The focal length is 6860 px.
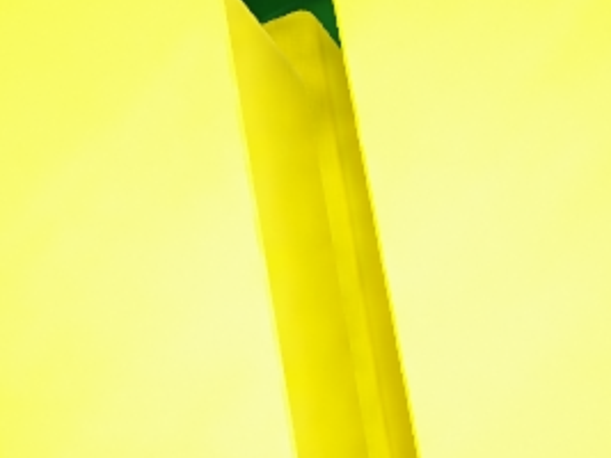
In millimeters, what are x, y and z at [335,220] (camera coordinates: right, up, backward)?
(3, 1, -619)

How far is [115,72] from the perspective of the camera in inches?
24.09

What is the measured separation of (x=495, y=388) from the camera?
0.58 m

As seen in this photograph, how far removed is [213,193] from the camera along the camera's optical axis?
0.60 meters

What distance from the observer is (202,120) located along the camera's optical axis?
60.5cm

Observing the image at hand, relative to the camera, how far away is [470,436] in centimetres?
57.6

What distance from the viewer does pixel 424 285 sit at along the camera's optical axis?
586 mm

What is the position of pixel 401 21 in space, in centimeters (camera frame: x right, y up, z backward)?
(0.8, 1.8, -60.1)

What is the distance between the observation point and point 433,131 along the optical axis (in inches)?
23.38

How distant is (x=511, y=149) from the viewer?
589mm

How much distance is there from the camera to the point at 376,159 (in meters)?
0.59

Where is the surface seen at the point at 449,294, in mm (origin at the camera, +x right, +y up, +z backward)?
(12, -6, -584)
